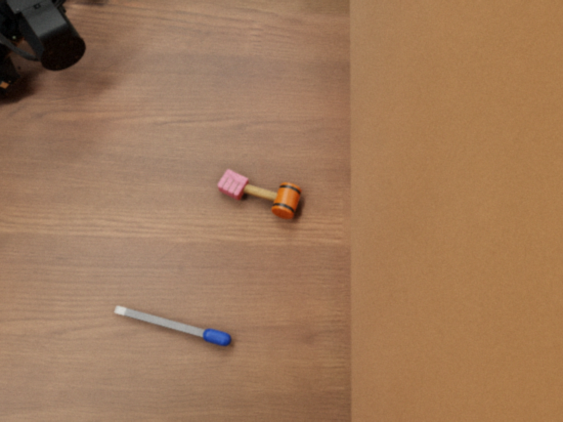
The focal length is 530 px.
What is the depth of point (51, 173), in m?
0.68
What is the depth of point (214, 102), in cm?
73.1
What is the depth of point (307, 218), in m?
0.68
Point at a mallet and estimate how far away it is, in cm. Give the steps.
Pixel: (287, 206)
Opposite edges: (220, 178), (296, 204)
Size in the image = √((296 − 220)² + (204 − 178)²) = 80 px
True size ≈ 10.1 cm
Distance from the camera = focal length × true size ÷ size in the image = 530 × 10.1 ÷ 80 = 66.9 cm
